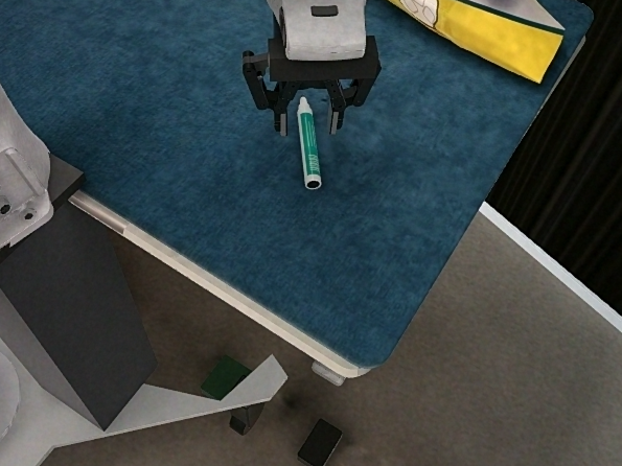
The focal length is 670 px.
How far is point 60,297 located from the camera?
31.47 inches

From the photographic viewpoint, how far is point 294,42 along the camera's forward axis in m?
0.53

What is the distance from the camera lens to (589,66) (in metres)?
1.12

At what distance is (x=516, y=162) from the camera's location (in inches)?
54.78

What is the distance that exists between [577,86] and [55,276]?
2.973 ft

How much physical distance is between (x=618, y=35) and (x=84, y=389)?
0.98 meters

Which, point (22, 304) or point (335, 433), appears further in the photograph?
point (335, 433)

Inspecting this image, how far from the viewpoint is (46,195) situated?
0.67 metres

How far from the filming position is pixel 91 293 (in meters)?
0.86

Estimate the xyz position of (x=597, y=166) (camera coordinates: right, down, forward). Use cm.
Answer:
(52.5, -12.2, 122.9)

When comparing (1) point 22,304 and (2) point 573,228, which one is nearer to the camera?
(1) point 22,304

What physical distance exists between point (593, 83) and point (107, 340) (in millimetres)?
889

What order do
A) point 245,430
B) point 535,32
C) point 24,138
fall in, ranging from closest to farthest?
point 24,138 < point 535,32 < point 245,430

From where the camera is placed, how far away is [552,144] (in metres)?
1.29

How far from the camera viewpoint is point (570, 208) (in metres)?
1.34

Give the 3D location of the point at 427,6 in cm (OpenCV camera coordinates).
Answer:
(13.9, -27.1, 80.4)

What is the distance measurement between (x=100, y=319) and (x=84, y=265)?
128 mm
